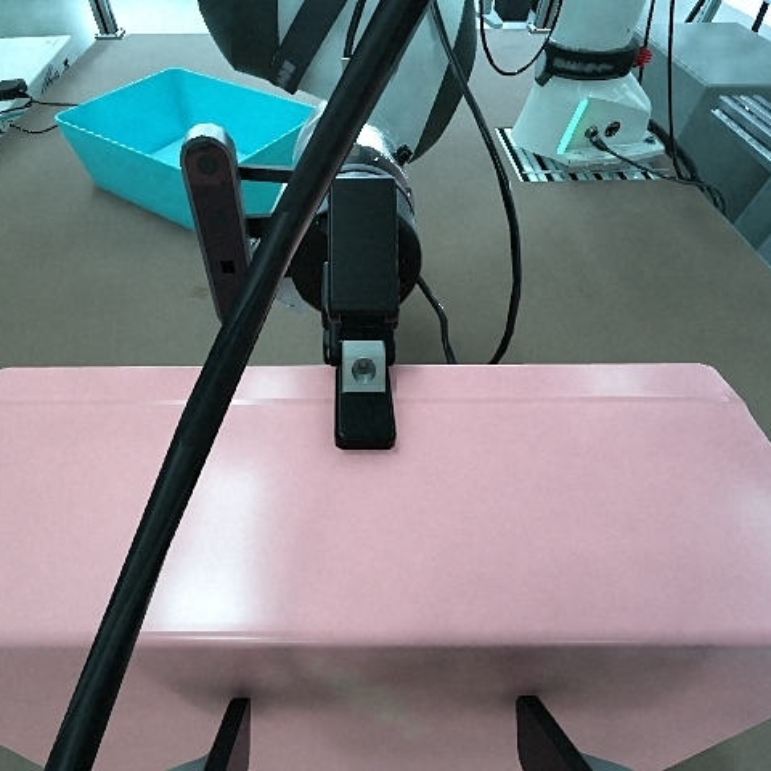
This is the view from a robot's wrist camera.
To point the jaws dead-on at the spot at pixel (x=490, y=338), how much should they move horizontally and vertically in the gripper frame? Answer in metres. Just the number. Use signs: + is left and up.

-0.163, +0.198

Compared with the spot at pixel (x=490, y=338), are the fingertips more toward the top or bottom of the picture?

bottom

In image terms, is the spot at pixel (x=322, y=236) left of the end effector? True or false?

true

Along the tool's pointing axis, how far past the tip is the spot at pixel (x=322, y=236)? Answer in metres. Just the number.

0.060

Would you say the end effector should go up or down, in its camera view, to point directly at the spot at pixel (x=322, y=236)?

up

